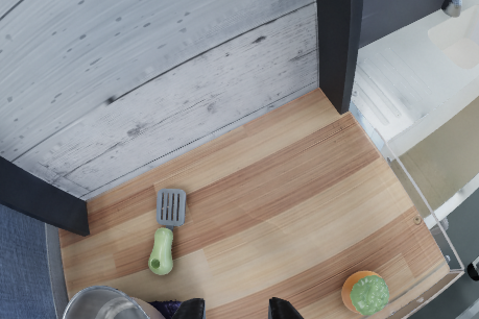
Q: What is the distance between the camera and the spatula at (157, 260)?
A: 24 centimetres.
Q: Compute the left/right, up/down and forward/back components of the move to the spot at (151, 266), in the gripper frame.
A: Left 8 centimetres, down 2 centimetres, forward 9 centimetres.
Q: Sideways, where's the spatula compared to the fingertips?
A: Left 8 centimetres.
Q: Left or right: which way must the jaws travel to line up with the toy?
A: Right.
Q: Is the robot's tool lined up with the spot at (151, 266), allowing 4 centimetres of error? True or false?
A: False.
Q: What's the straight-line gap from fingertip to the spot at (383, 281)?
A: 11 centimetres.
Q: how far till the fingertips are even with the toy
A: 2 centimetres.
